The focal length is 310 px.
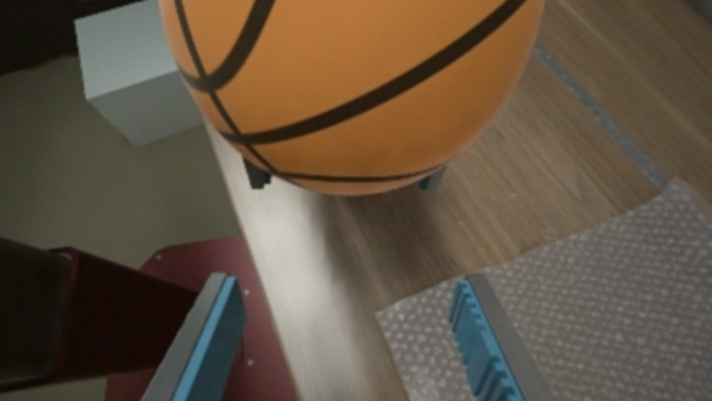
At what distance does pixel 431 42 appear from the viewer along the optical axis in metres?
0.068

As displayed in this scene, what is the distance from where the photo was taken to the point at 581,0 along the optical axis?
52.6 cm

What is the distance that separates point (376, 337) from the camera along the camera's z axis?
0.986 ft

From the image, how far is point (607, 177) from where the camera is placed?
1.280 feet

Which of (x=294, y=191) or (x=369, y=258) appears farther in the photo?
(x=294, y=191)

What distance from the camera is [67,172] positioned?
1.297m

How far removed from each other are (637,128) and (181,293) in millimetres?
730

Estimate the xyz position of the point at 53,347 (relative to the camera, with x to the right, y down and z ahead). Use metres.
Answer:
(-0.296, 0.144, 0.285)

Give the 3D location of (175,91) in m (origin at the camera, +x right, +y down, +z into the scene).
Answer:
(-0.721, -0.425, 1.241)

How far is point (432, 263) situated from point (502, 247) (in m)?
0.081

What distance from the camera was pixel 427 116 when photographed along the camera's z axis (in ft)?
0.257

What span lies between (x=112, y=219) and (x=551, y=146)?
148.0 centimetres

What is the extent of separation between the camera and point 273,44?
67 millimetres

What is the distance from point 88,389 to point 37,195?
0.828 meters

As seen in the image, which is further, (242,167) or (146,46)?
(146,46)

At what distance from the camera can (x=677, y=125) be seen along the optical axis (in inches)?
16.88

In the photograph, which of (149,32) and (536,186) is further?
(149,32)

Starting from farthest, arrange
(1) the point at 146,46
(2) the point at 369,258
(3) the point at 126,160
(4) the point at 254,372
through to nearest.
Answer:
1. (3) the point at 126,160
2. (1) the point at 146,46
3. (4) the point at 254,372
4. (2) the point at 369,258

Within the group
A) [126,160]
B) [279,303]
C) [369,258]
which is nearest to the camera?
[279,303]

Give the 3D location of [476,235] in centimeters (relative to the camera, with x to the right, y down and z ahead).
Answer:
(13.2, 4.1, 35.1)

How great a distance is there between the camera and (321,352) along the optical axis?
0.292 meters

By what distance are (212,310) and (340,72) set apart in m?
0.075

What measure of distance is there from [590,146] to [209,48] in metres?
0.469
